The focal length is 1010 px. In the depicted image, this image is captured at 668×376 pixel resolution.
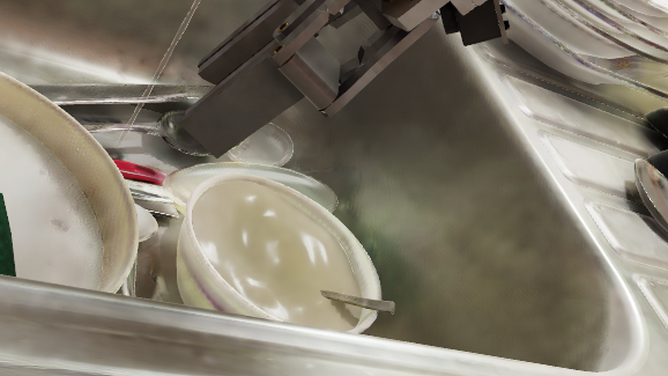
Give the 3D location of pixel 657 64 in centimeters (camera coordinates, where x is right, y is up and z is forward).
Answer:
(22.5, 8.6, 70.4)

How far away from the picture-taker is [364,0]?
1.282 ft

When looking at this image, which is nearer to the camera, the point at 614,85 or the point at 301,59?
the point at 301,59

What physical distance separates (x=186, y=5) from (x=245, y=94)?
25.9cm

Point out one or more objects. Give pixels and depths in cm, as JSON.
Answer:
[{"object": "metal utensil", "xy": [140, 189], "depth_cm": 56.6}]

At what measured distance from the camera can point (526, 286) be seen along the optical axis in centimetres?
50.9

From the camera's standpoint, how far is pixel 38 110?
46.1 cm

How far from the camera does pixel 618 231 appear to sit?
1.653 ft

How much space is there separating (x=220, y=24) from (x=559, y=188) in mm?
268

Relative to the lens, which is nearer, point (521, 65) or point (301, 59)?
point (301, 59)

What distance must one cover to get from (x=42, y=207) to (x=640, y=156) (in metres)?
0.361

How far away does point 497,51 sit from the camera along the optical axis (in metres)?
0.614

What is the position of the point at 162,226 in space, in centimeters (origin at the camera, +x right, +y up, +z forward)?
(-9.6, -2.1, 56.7)

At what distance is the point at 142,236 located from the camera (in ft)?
1.736

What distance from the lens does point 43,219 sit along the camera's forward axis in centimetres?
43.3

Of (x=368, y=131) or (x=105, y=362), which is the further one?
(x=368, y=131)

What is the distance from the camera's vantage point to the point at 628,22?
65.6 centimetres

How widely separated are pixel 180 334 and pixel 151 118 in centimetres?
37.9
